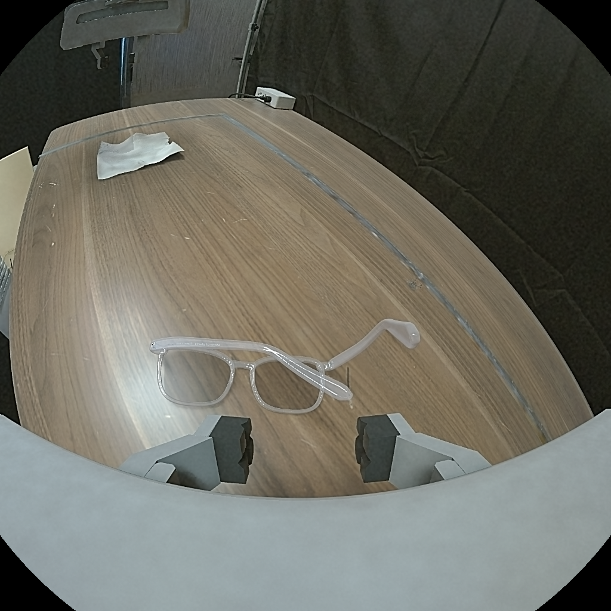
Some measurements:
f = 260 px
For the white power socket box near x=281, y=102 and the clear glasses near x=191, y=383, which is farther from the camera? the white power socket box
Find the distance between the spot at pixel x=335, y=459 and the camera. 17.9 cm
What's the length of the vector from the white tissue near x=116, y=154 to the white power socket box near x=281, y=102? 55.4 cm
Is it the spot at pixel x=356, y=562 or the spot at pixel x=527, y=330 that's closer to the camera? the spot at pixel x=356, y=562
